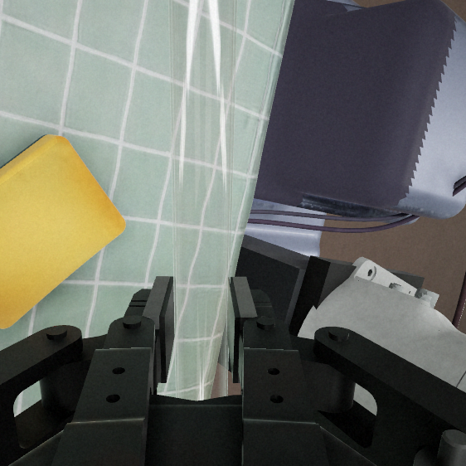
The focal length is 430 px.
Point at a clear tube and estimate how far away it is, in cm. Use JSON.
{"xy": [202, 121], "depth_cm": 12.4}
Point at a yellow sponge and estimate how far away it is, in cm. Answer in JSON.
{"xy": [42, 208], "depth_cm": 23.4}
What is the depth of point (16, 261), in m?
0.23
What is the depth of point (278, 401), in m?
0.08
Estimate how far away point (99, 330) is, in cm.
31.1
